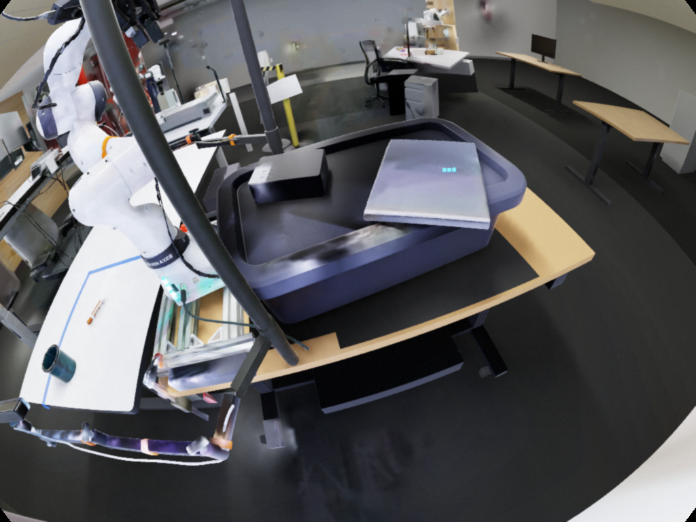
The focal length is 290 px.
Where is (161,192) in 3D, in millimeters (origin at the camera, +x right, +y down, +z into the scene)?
(-985, -361, 1309)

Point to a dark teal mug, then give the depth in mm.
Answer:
(58, 360), 556 mm

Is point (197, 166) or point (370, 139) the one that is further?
point (197, 166)

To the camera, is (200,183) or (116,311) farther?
(200,183)

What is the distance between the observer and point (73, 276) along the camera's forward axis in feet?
3.134

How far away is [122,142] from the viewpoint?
45.2cm

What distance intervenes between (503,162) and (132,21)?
760 mm

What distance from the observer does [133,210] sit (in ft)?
1.612

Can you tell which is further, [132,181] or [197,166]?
[197,166]

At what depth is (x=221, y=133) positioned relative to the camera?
1.777m

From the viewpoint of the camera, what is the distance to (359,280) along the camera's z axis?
23.13 inches

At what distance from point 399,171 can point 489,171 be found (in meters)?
0.223

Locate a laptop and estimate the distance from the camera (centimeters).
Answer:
(419, 183), 51.9 centimeters

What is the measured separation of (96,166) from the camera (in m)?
0.409

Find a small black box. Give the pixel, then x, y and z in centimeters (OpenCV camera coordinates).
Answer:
[283,169], at (-13.4, -19.0, 58.2)

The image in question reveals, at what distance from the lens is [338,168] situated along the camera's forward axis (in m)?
0.655

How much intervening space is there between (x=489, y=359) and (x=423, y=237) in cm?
96.5

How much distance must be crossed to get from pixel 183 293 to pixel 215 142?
1.706ft

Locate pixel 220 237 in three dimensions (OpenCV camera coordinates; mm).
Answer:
(-241, -44, 520)

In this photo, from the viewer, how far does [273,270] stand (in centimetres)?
45.1
